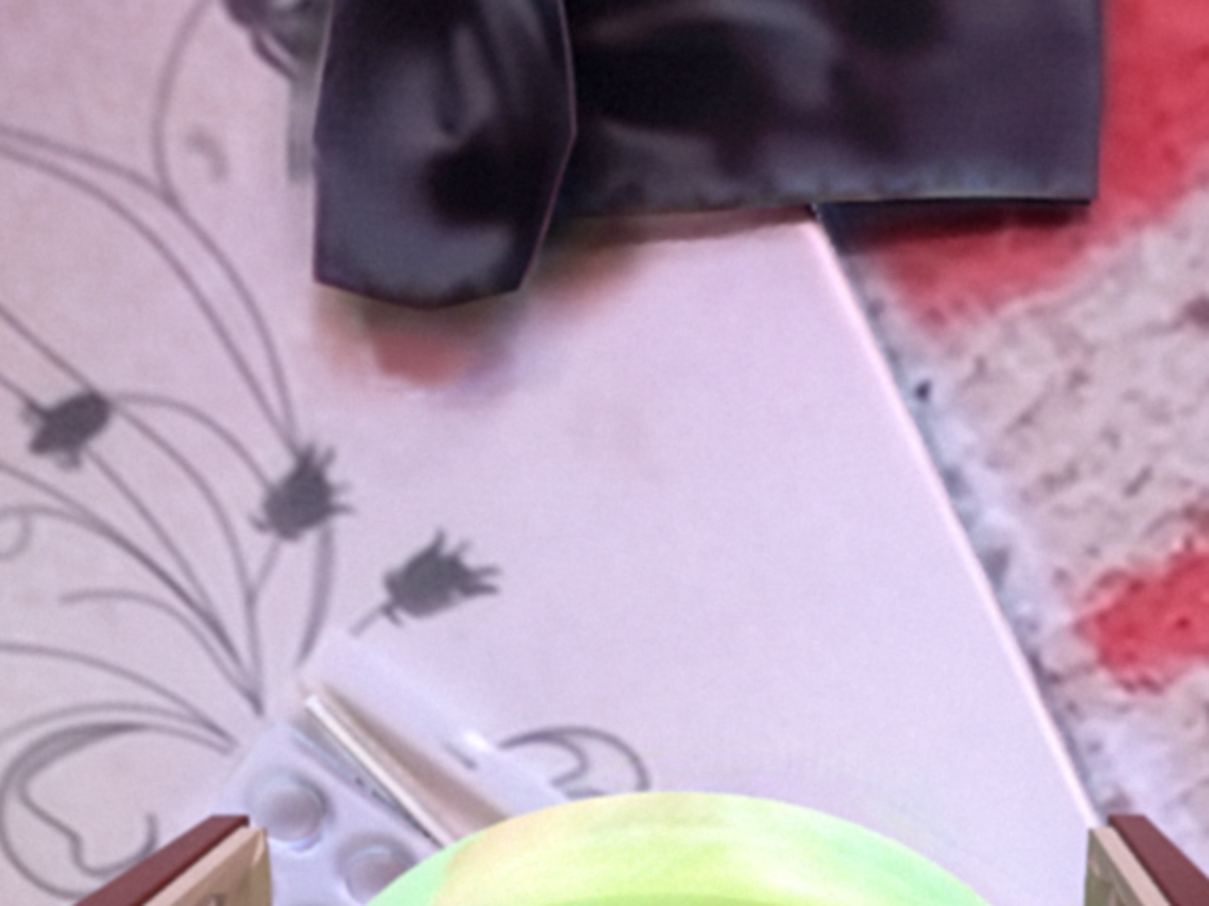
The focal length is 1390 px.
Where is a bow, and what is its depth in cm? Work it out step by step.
Pixel: (435, 37)
Edges: (330, 14), (1098, 14)
Apparent size = 1098 − 330 = 768 px
Physical size ≈ 12.2 cm
Depth = focal length × physical size ÷ apparent size = 1390 × 12.2 ÷ 768 = 22.1 cm
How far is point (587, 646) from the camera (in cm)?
26.4
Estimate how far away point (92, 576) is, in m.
0.26
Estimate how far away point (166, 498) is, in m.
0.25
